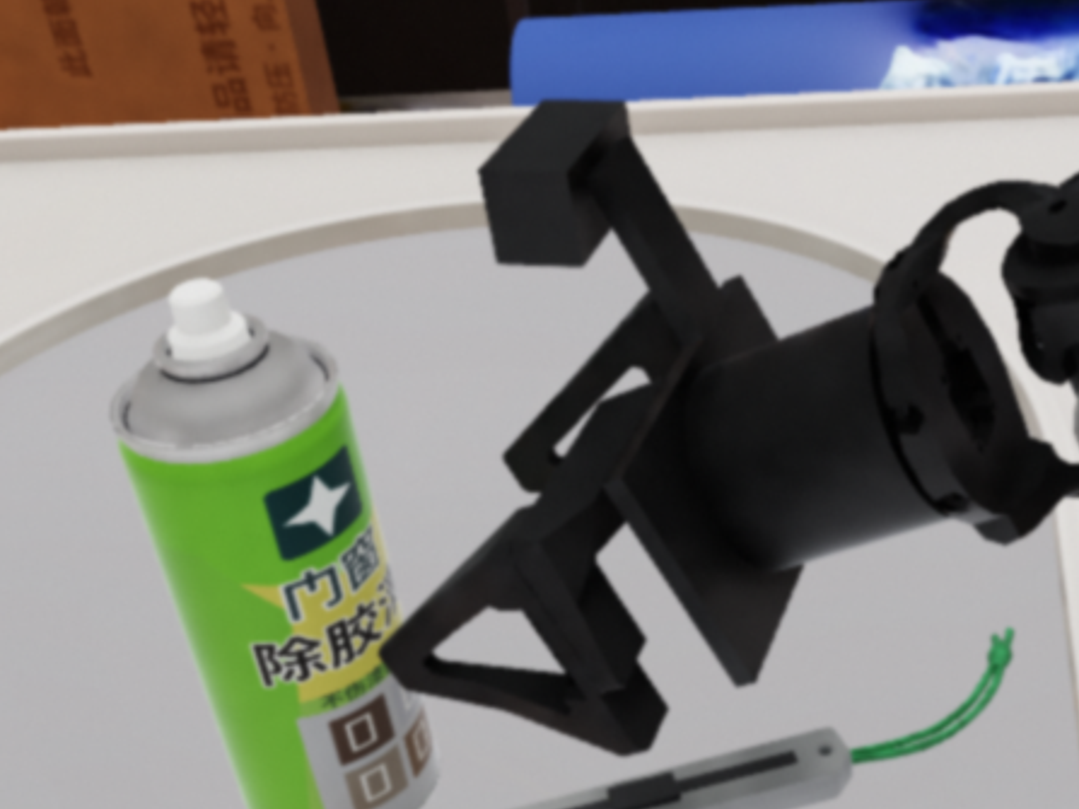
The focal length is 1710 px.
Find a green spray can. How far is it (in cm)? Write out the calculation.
Position in the image: (305, 745)
Opposite edges: (174, 601), (381, 527)
Span in the image = √((381 - 174)² + (601 - 527)²) = 220 px
Actual span ≈ 6.3 cm
Depth = focal length × actual span / span in the image = 1710 × 6.3 / 220 = 49.0 cm
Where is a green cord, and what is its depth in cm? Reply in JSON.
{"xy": [862, 754], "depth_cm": 56.3}
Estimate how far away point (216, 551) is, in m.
0.480
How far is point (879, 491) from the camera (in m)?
0.410
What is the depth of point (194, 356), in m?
0.467
